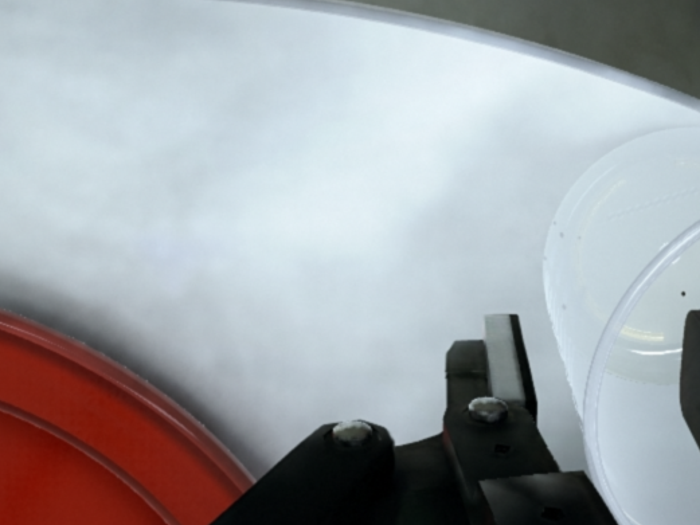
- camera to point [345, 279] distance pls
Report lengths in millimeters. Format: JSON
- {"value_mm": 236}
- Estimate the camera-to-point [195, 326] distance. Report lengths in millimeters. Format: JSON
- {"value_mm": 241}
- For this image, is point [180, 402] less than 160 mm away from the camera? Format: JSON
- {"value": false}
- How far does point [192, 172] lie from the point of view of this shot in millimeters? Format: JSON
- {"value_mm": 228}
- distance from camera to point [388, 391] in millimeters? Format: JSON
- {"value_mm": 246}
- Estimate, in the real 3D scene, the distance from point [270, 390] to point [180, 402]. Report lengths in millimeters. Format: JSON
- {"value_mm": 25}
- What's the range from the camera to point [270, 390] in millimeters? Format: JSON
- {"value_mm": 247}
